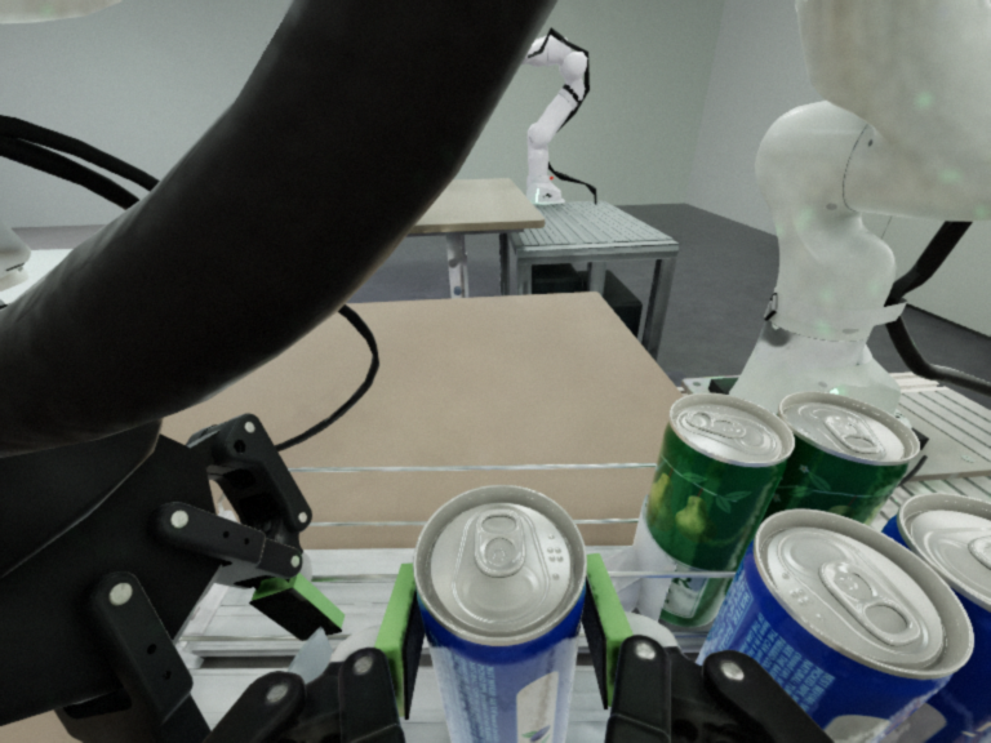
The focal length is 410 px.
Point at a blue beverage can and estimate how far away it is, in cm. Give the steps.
Position in the image: (528, 566)
Endpoints: (420, 614), (581, 614)
Apparent size = 581 − 420 = 161 px
Actual size ≈ 4.5 cm
Depth = focal length × actual size ÷ apparent size = 410 × 4.5 ÷ 161 = 11.5 cm
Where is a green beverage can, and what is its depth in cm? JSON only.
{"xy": [710, 506], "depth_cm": 18.5}
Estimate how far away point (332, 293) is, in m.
0.04
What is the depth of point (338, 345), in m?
0.58
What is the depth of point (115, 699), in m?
0.12
